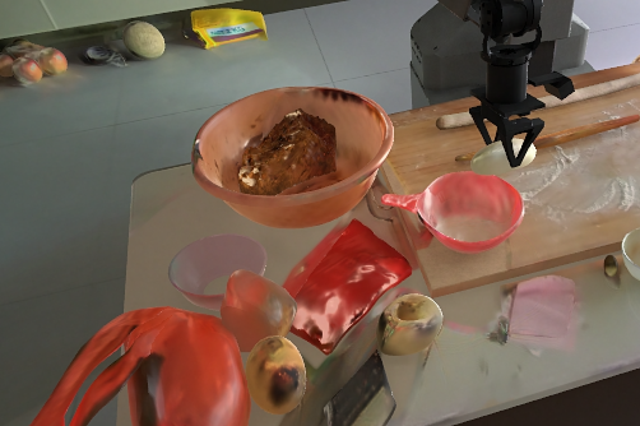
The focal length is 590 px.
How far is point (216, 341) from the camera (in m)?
0.743
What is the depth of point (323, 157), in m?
1.091
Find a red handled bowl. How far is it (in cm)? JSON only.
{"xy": [469, 200], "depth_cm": 100.1}
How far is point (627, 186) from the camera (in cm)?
102.3
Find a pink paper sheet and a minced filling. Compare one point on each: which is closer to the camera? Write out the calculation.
Pink paper sheet: pixel (527, 315), depth ≈ 85.0 cm
Minced filling: pixel (290, 144), depth ≈ 108.0 cm
Compare the depths: 85.0 < 108.0
Closer to the camera: pink paper sheet
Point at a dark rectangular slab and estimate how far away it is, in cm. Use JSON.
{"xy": [370, 411], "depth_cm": 74.6}
